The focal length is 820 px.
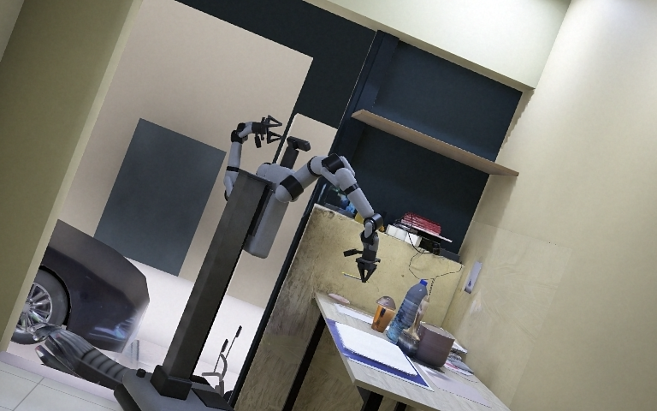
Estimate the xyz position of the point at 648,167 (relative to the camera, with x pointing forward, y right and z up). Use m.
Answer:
(2.573, 0.998, 0.119)

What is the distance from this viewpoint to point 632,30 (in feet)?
10.204

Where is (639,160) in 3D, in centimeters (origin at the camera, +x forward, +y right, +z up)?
(264.7, 99.9, 14.4)

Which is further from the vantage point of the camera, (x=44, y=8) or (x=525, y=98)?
(x=525, y=98)

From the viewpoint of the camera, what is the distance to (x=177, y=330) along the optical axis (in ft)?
11.920

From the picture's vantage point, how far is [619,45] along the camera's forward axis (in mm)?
3175

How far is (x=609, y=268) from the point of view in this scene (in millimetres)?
2564

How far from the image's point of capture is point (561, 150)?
334.9 centimetres

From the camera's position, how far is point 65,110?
3.795 metres

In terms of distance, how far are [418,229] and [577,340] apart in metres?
1.549

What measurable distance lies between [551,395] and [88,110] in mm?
2406

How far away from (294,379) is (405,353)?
934 millimetres

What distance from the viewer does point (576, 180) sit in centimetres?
308.6

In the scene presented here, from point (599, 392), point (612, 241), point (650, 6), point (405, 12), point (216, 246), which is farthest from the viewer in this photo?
point (405, 12)

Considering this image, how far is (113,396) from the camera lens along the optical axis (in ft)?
12.865

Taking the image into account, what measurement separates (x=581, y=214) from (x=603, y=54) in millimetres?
772

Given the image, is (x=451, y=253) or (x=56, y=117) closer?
(x=56, y=117)
